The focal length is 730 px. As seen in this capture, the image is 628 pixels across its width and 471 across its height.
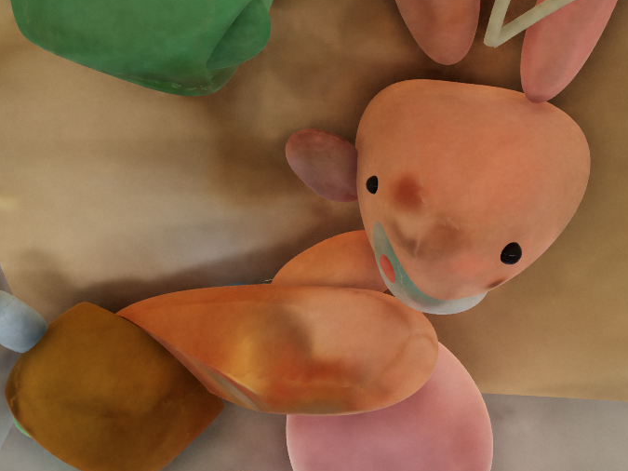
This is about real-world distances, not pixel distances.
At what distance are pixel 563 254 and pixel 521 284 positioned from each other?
0.013 m

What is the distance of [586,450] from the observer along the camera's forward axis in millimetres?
180

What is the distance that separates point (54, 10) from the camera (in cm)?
7.2

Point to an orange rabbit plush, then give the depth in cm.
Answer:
[436,190], 9.5 cm

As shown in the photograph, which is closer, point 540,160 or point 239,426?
point 540,160

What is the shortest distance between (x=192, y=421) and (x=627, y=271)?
0.322 feet

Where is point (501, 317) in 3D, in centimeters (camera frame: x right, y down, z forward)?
(4.4, 1.9, 16.9)

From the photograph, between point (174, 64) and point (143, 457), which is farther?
point (143, 457)

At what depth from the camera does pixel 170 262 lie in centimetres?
15.8

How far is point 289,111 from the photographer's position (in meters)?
0.127

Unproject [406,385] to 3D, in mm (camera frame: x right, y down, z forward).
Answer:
(15, 25, 120)

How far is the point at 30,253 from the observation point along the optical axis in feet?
0.515

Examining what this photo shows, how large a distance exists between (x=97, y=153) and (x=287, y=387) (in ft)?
0.184

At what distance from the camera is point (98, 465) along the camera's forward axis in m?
0.145

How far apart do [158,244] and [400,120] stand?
71 millimetres

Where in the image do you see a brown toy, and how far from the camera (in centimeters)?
[106,387], 14.1 centimeters

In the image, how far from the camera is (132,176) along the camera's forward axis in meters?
0.140

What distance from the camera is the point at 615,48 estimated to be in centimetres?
11.1
